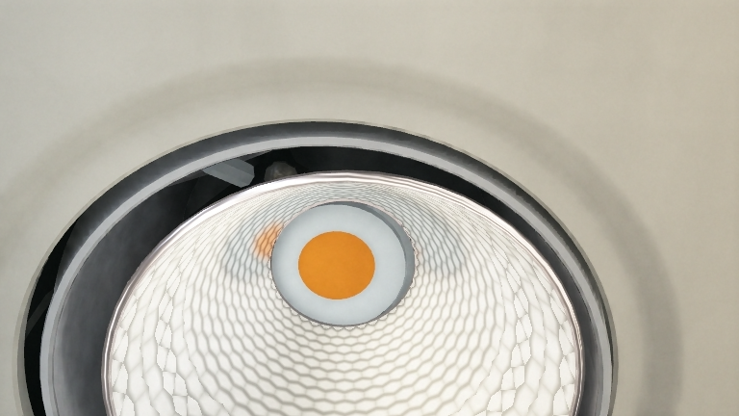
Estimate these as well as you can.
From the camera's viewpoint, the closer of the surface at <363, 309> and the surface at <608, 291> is the surface at <608, 291>.
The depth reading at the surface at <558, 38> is ten centimetres.
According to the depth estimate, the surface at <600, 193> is eleven centimetres from the camera.
